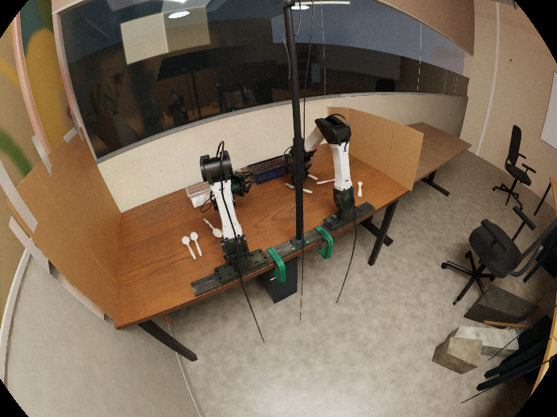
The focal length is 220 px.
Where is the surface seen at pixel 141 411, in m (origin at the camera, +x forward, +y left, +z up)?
(0.413, 0.457, -0.696)

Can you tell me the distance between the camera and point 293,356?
3.767 feet

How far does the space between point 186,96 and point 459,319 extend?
2403 mm

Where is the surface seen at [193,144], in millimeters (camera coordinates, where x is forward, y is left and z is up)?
(1205, 504, 380)

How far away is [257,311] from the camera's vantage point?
1.41 metres

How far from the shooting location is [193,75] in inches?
39.76

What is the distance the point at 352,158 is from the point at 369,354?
1.34 metres

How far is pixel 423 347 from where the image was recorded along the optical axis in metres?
1.05

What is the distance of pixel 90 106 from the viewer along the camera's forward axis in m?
0.78

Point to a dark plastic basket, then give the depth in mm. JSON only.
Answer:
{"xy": [270, 176], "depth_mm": 1287}

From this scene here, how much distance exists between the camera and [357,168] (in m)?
1.38

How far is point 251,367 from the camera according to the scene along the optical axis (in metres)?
1.10

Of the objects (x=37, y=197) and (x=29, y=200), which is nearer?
(x=29, y=200)

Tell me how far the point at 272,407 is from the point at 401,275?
134.1cm

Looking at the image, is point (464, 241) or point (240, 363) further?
point (464, 241)

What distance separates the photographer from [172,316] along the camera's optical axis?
136.2cm

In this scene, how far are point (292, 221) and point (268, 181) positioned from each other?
377 millimetres

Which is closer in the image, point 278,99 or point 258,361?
point 258,361
